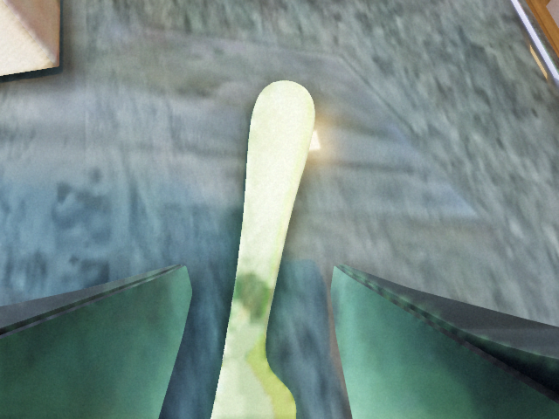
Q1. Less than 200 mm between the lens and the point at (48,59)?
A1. Yes

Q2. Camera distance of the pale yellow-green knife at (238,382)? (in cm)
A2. Looks like 9.9 cm.

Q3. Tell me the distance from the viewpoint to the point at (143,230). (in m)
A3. I'd say 0.117 m.

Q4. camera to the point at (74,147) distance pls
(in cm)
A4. 12.8 cm or so.

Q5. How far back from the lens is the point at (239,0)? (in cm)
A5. The depth is 15.4 cm.

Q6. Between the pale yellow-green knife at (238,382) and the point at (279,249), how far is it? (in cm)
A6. roughly 3.9 cm

